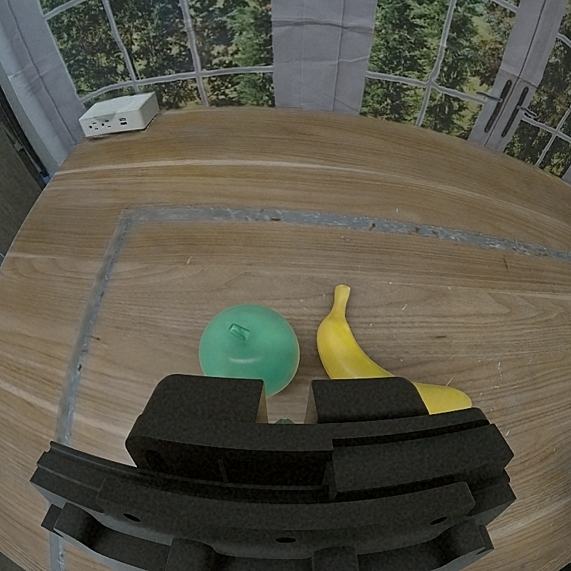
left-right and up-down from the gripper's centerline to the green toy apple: 1 cm to the left, then 3 cm up.
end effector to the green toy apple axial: 4 cm.
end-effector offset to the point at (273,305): 1 cm to the left, then 1 cm up, then 13 cm forward.
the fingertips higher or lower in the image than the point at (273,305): Lower.
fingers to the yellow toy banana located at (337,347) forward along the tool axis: 8 cm.
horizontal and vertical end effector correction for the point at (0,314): 37 cm to the left, then 0 cm up.
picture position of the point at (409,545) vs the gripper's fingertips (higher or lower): Lower.
